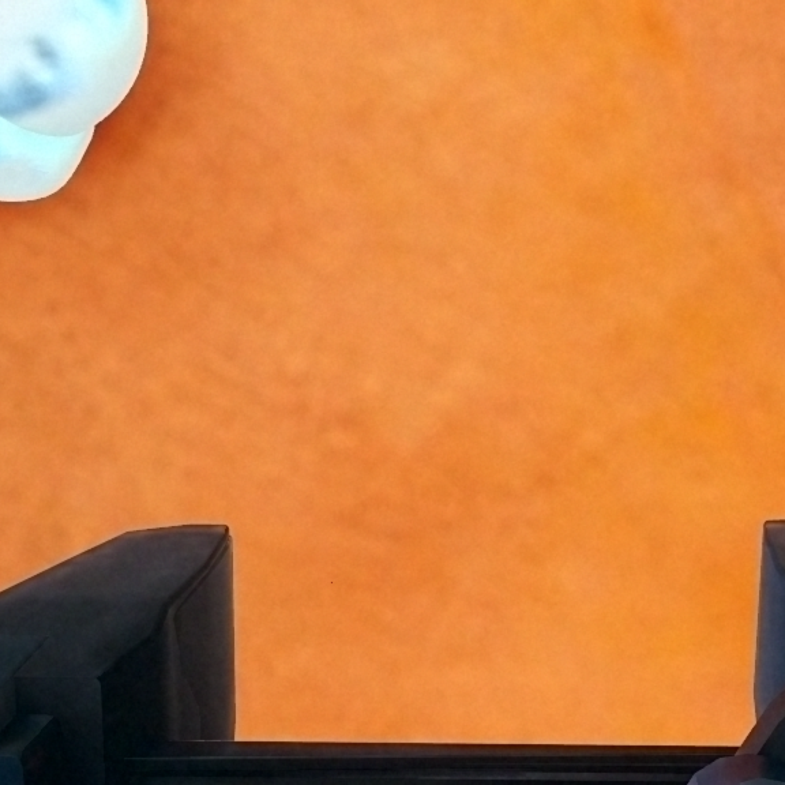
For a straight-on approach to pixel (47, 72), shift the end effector 6.4 cm left and 6.2 cm up.
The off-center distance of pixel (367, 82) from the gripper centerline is 2.3 cm left.
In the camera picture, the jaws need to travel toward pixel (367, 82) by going up.
